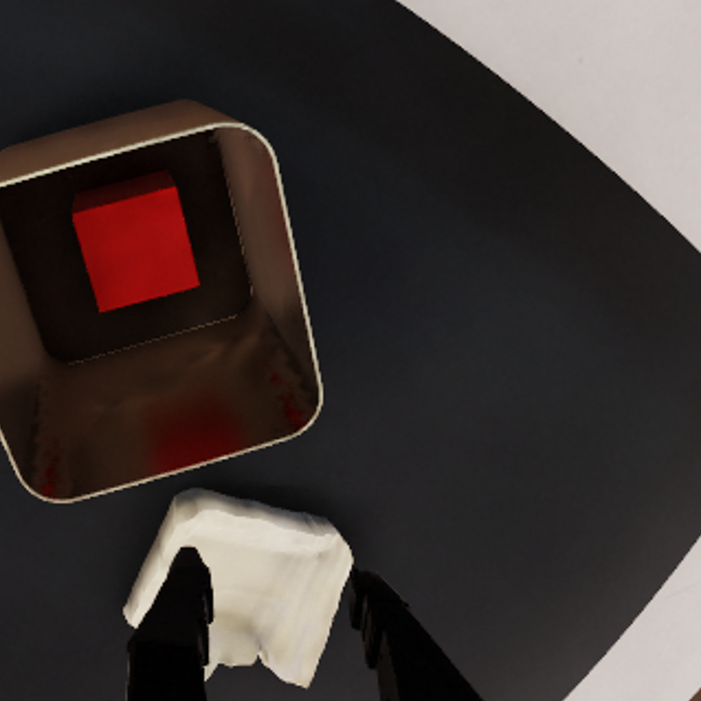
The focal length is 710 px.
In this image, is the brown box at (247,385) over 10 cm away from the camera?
yes
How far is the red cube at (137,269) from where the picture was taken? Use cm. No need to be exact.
It's roughly 19 cm from the lens.
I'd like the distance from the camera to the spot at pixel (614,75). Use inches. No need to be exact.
About 10 in from the camera.
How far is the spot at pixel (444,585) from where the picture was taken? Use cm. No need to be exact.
That's 32 cm.
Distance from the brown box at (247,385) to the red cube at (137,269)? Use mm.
Estimated: 44 mm.
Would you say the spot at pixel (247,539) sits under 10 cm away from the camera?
no
